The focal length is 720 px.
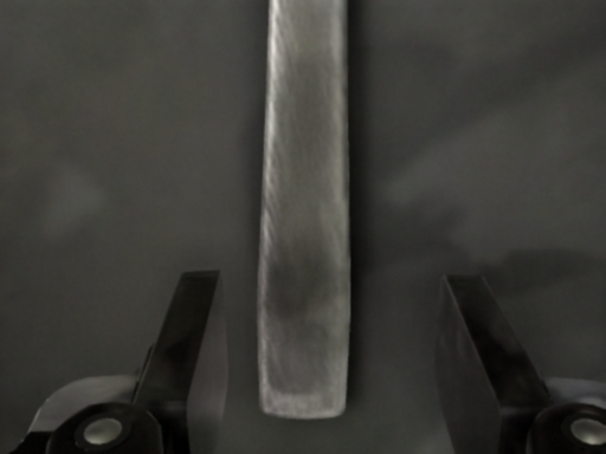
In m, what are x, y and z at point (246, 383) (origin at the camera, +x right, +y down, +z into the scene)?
(-0.012, 0.033, 0.152)

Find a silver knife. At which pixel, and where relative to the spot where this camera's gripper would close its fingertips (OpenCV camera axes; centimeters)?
[292, 187], offset (-0.6, -2.2, -0.1)

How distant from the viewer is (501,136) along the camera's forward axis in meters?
0.122

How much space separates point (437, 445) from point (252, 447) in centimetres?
4.2

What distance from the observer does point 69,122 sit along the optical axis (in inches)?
4.72

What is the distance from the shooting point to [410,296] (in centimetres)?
14.0

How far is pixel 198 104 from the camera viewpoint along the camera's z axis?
0.389 ft

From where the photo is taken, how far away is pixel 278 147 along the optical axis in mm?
118

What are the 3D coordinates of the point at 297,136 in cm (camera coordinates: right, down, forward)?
(-0.1, -1.5, 11.7)

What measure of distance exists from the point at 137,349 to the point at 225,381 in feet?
0.111

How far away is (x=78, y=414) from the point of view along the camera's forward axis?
0.254 feet

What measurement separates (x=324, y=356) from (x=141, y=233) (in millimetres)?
43

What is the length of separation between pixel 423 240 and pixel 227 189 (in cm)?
3.7

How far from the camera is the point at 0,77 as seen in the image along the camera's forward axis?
0.380 feet

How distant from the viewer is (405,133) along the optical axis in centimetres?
12.1

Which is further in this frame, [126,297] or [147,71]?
[126,297]

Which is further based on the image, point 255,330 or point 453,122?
point 255,330
